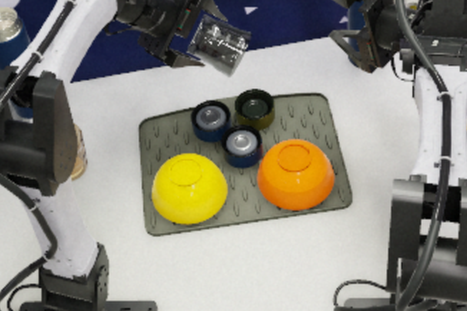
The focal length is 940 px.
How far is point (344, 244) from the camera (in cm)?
136.8
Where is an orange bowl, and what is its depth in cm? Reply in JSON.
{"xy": [287, 187], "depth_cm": 139.6}
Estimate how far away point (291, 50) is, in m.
1.65
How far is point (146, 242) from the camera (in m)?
1.41
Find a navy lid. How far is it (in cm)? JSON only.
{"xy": [235, 146], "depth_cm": 147.1}
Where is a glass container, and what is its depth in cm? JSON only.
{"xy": [219, 48], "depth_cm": 134.3}
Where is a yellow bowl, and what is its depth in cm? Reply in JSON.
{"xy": [182, 194], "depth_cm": 140.2}
